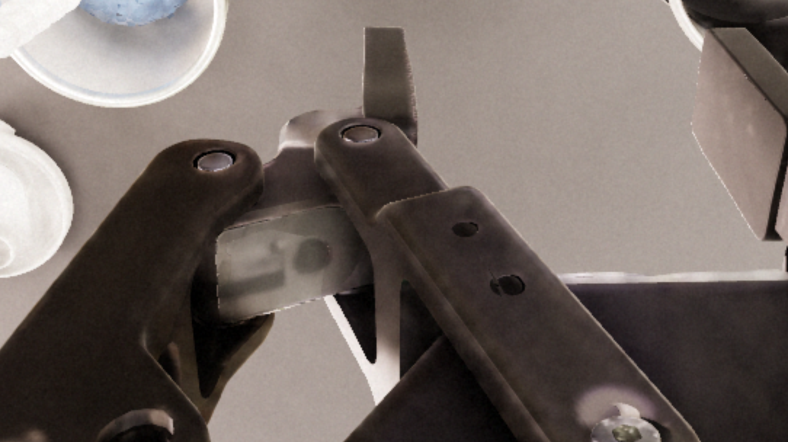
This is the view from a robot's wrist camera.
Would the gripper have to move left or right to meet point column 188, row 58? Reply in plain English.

Easy: left.

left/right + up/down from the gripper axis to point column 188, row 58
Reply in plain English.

Move the gripper 10.5 centimeters left and 7.7 centimeters down.

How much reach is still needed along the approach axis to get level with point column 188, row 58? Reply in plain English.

17.6 centimeters forward.

